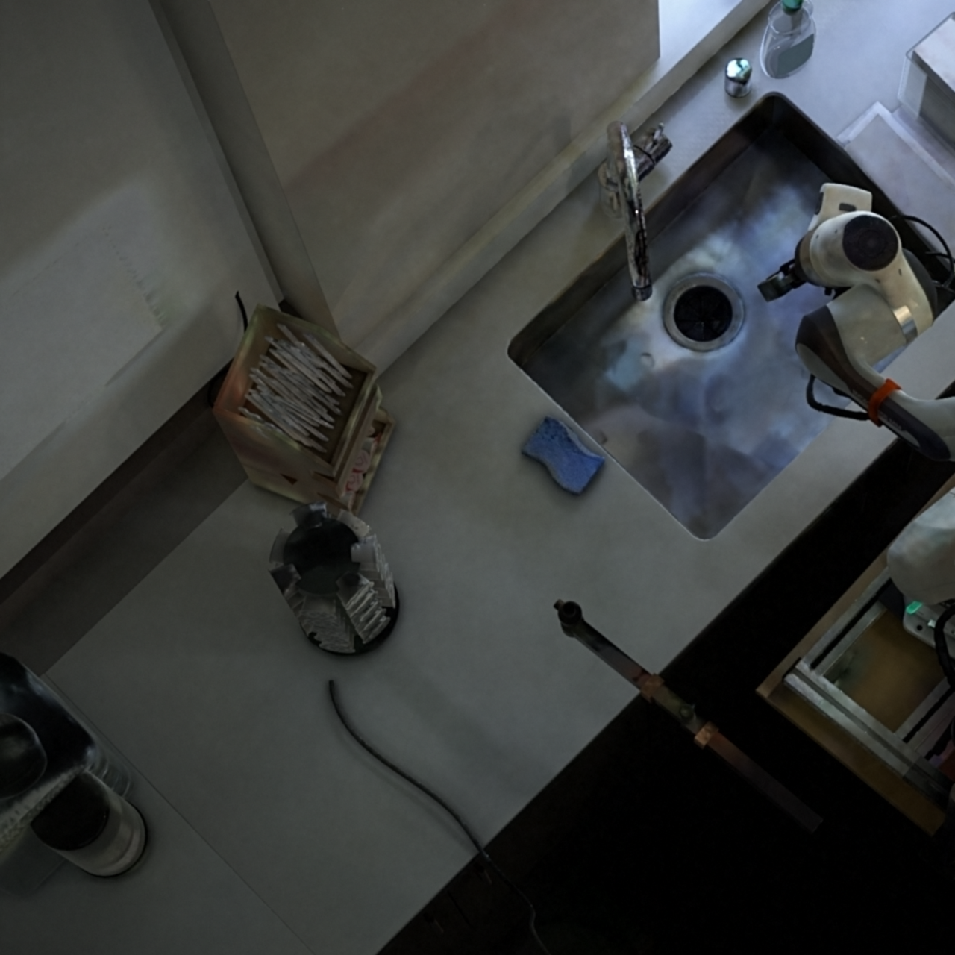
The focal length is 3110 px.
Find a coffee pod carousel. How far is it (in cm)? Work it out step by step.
Position in the image: (321, 580)
Opposite edges: (289, 605), (381, 552)
Apparent size = √((381 − 289)² + (605 − 552)²) = 106 px
Real size ≈ 14.2 cm
Depth = focal length × real size ÷ apparent size = 3110 × 14.2 ÷ 106 = 416.6 cm
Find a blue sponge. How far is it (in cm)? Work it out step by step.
Position in the image: (561, 454)
Opposite edges: (535, 430), (591, 480)
Apparent size = √((591 − 535)² + (480 − 430)²) = 75 px
Real size ≈ 10.8 cm
Depth = focal length × real size ÷ apparent size = 3110 × 10.8 ÷ 75 = 447.8 cm
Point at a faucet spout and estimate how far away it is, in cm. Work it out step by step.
Position in the image: (633, 215)
Opposite edges: (611, 121), (644, 300)
Apparent size = √((644 − 611)² + (300 − 121)²) = 182 px
Real size ≈ 24.7 cm
Depth = focal length × real size ÷ apparent size = 3110 × 24.7 ÷ 182 = 422.1 cm
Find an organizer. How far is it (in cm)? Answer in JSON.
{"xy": [283, 411], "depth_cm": 411.6}
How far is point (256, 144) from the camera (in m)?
3.598
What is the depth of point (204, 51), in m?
3.389
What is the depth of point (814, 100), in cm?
455.6
